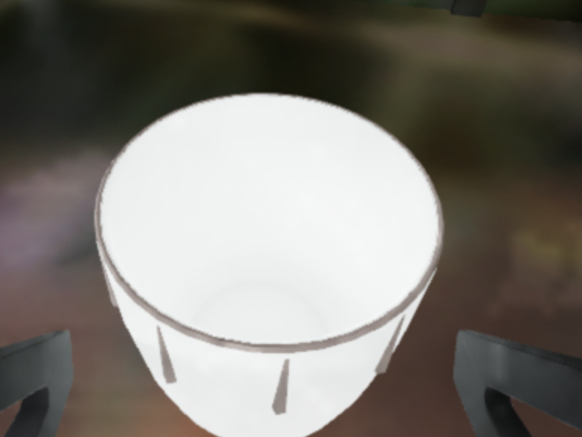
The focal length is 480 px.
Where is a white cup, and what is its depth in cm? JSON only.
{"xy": [295, 217], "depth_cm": 16.6}
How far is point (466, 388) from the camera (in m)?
0.114
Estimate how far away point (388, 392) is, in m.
0.158
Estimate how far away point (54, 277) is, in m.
0.190
